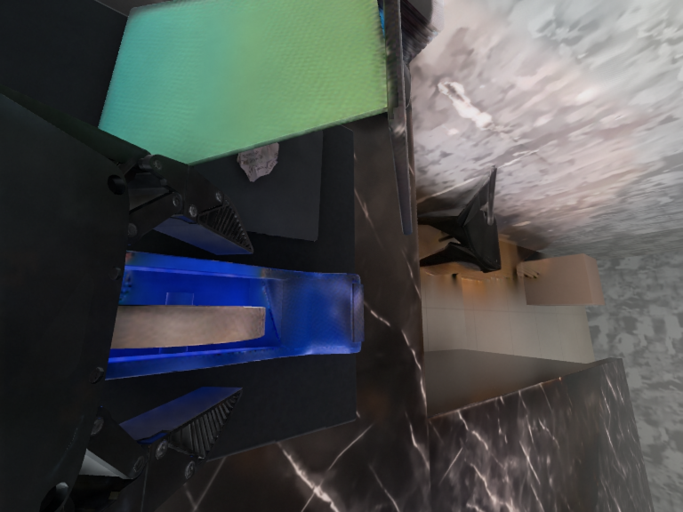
[request] Depth of the spot at (143, 341) minus depth of the spot at (98, 198)? Tell me briefly.
[reply] Something like 31 mm.
[request] Which has the larger depth value, the tape roll at pixel (209, 327) or the spot at (175, 289)? Tell me briefly.
[reply] The spot at (175, 289), by depth.
[request] Check whether the spot at (191, 455) lies at a greater depth than the spot at (268, 301). Reply YES or NO.
[reply] NO
